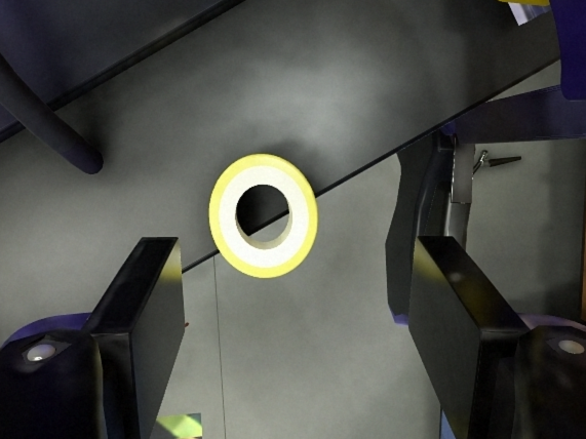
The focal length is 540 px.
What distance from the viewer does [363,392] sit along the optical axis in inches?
42.53

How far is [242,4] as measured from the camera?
18.3 cm

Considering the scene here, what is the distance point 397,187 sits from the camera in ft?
3.348

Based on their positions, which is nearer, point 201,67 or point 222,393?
point 201,67

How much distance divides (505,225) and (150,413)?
105.1cm

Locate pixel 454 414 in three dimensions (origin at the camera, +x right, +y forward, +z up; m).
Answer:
(0.025, 0.084, -0.030)

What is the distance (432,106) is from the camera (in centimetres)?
19.1

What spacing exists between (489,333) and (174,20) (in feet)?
0.462

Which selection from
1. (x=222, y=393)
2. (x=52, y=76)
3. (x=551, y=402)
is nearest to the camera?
(x=551, y=402)

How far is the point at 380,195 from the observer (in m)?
1.021

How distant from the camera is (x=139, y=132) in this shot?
18.6cm

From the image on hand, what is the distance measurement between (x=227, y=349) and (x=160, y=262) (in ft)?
3.265

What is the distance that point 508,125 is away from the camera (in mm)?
178

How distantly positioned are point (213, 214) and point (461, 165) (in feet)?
0.363

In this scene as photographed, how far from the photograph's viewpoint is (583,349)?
0.063 metres

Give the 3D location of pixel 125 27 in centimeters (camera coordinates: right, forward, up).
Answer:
(-5.3, 17.0, 6.1)

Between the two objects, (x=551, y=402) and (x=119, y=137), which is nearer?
(x=551, y=402)

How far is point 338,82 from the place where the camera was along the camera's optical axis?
0.188 metres

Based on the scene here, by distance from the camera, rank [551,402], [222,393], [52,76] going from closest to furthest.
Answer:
[551,402] → [52,76] → [222,393]

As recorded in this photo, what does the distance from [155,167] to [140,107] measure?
0.021 m

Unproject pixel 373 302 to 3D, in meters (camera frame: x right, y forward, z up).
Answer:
(0.155, 1.052, -0.160)

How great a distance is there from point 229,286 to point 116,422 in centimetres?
97.1
